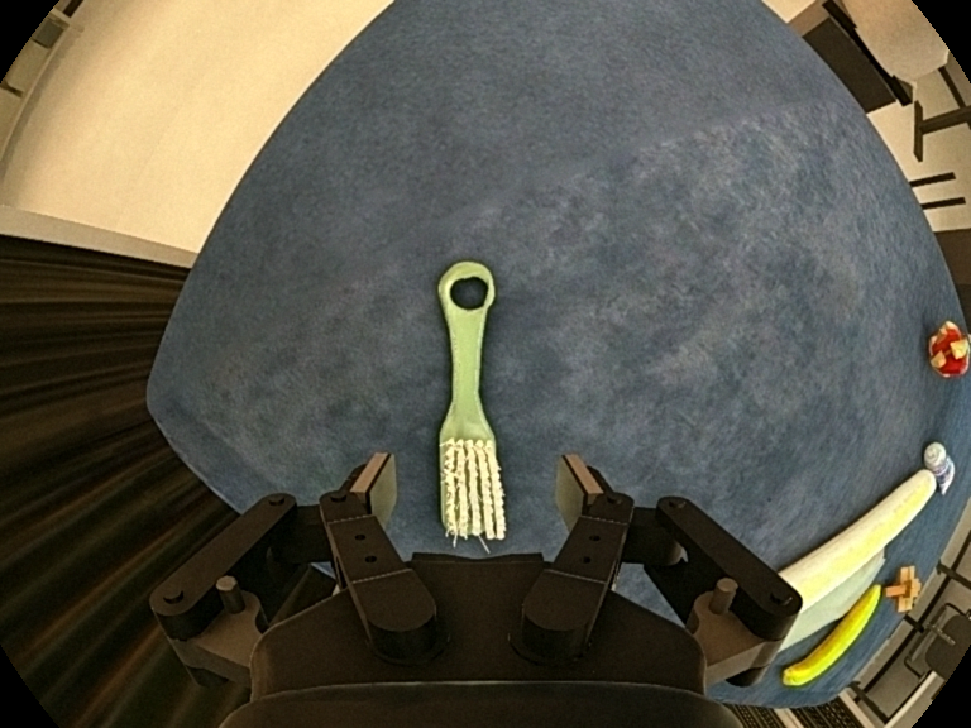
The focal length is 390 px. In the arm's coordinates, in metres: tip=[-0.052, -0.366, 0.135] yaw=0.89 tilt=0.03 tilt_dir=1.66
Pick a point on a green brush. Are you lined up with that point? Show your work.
Green brush: pixel (463, 492)
Where the gripper would land: (473, 432)
Gap right in the picture ≈ -0.005 m
Gap up in the picture ≈ -0.031 m
Picture right, in the arm's axes = (cos(yaw), sin(yaw)) = (cos(0.89), sin(0.89)) = (0.629, 0.777)
Picture up, in the arm's axes = (-sin(yaw), cos(yaw)) = (-0.777, 0.629)
Move = gap right × picture right + gap up × picture up = -0.005 × (0.629, 0.777) + (-0.031) × (-0.777, 0.629) = (0.021, -0.023) m
Target = tip + move = (-0.052, -0.366) + (0.021, -0.023) = (-0.031, -0.389) m
Length of the move = √(0.021² + (-0.023)²) = 0.031 m
Lined up (within 0.02 m)? 0.031 ≥ 0.02, so no
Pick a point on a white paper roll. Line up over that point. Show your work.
White paper roll: pixel (841, 579)
Where the gripper would land: (473, 432)
Gap right in the picture ≈ 0.344 m
Gap up in the picture ≈ -0.159 m
Picture right, in the arm's axes = (cos(yaw), sin(yaw)) = (cos(0.89), sin(0.89)) = (0.629, 0.777)
Picture up, in the arm's axes = (-sin(yaw), cos(yaw)) = (-0.777, 0.629)
Move = gap right × picture right + gap up × picture up = 0.344 × (0.629, 0.777) + (-0.159) × (-0.777, 0.629) = (0.340, 0.167) m
Target = tip + move = (-0.052, -0.366) + (0.340, 0.167) = (0.288, -0.199) m
Length of the move = √(0.340² + 0.167²) = 0.379 m
Lined up to begin with (within 0.02 m)? 0.379 ≥ 0.02, so no
